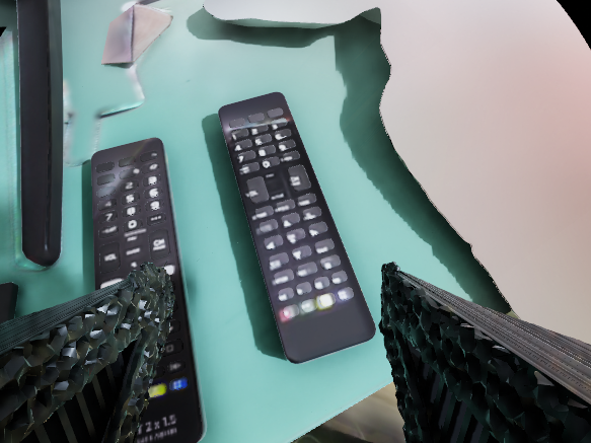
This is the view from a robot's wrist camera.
- What's nearer the camera in this picture, point (37, 220) or the folded paper scrap located at (139, 20)? Answer in a sentence.
- In this photo, of point (37, 220) and the folded paper scrap located at (139, 20), the one closer to the camera is point (37, 220).
- What depth does the camera see the black remote located at (284, 236) at? Answer in a sentence.
- The estimated depth of the black remote located at (284, 236) from the camera is 7.7 inches.
- I want to know how far point (516, 237) is from the camera. Answer in a sentence.
- Point (516, 237) lies at roughly 7.6 inches from the camera.
